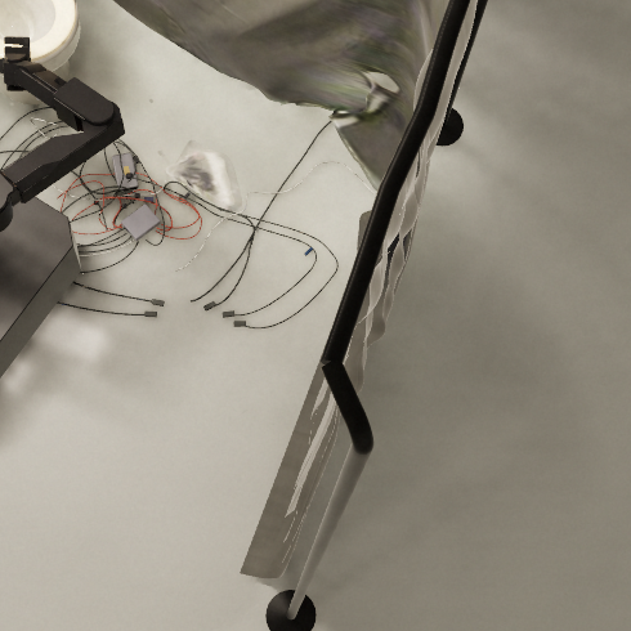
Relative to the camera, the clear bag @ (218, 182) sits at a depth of 13ft.
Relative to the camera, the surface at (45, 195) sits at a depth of 13ft.
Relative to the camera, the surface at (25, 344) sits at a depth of 13ft.
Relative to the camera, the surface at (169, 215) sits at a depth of 13ft.
